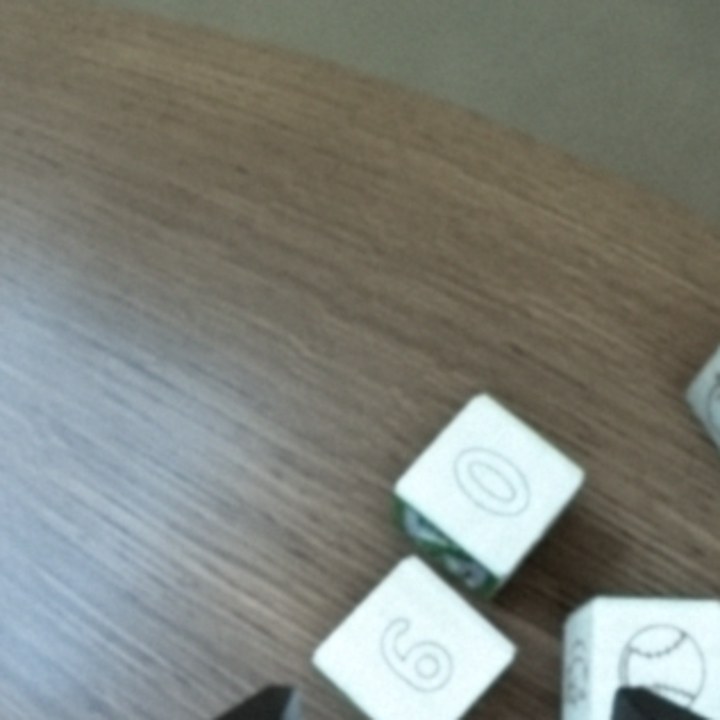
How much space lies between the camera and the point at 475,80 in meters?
0.23

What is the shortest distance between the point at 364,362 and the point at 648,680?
0.354 feet

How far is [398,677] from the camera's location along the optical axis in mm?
140

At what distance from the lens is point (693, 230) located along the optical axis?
0.731ft

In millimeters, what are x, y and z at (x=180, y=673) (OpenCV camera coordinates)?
(-44, 73, 170)

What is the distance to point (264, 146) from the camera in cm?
24.3

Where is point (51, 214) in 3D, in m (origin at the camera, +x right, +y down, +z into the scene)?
(-0.099, -0.050, 0.236)

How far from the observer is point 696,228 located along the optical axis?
0.22m

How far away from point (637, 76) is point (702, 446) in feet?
0.34

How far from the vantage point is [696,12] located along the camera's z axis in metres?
0.17

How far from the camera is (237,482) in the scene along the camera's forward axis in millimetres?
192

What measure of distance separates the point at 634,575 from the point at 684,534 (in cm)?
1.8

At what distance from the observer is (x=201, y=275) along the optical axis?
221 millimetres
